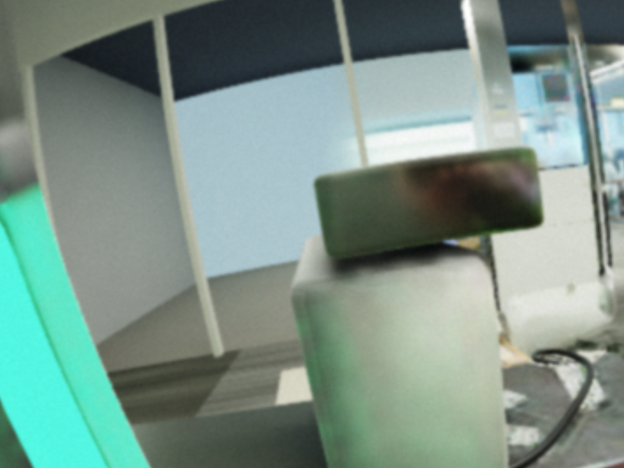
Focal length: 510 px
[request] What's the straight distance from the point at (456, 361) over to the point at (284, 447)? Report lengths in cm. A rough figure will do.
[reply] 17
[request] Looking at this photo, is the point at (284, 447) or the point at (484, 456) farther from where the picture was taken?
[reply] point at (284, 447)
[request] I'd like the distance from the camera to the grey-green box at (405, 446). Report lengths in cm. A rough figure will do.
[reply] 11
